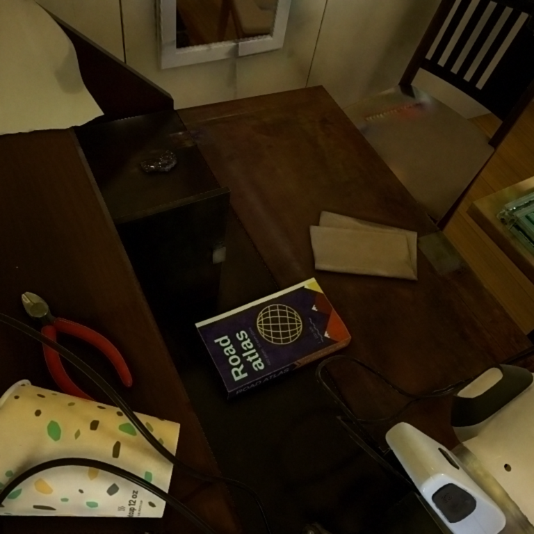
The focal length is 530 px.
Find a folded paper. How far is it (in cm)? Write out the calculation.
Location: (338, 250)
Opposite edges: (310, 239), (416, 250)
Size in pixels = √((416 − 310)² + (250 − 239)²) = 107 px
Physical size ≈ 18.3 cm
Depth = focal length × physical size / size in pixels = 530 × 18.3 / 107 = 90.6 cm
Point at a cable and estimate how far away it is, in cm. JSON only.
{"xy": [206, 476], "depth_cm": 37.2}
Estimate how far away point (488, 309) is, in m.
0.846
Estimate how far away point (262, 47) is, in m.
1.540
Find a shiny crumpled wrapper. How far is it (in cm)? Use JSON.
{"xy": [167, 163], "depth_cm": 90.7}
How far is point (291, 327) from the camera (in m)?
0.731
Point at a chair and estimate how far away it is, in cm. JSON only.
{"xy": [441, 160], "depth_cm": 153.0}
